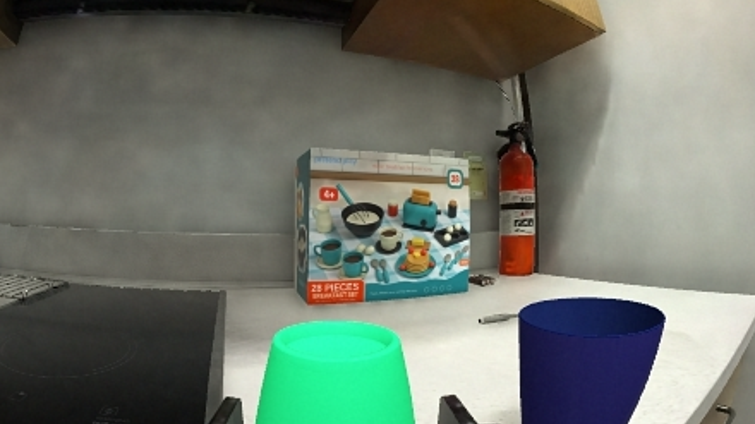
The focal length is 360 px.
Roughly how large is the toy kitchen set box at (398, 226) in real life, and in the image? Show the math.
Actual span ≈ 30.0 cm
Edge pixels: (295, 226), (469, 226)
Span in pixels = 469 - 295 = 174 px
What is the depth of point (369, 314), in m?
0.47
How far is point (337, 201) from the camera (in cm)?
54.3
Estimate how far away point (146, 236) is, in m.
0.60
